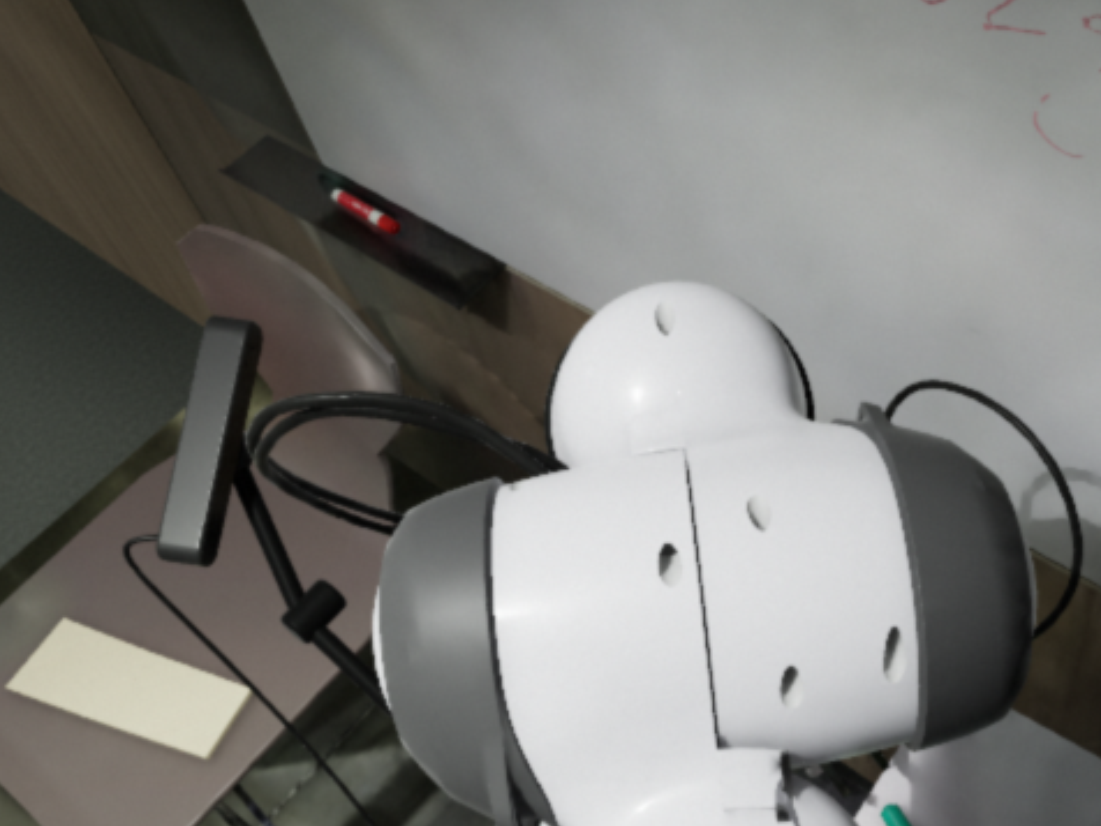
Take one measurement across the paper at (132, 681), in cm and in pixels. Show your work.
True span ≈ 9.2 cm
Opposite edges: (115, 728), (144, 650)
Span in pixels = sqrt((144 - 115)^2 + (728 - 650)^2) = 83 px
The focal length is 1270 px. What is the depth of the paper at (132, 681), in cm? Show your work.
Distance = focal length * true span / span in pixels = 1270 * 9.2 / 83 = 140.8 cm
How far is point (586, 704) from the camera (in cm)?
37.9
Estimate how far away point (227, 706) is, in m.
1.335
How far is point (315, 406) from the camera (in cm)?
46.0
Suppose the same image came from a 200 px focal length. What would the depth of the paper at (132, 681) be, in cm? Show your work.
Distance = focal length * true span / span in pixels = 200 * 9.2 / 83 = 22.2 cm
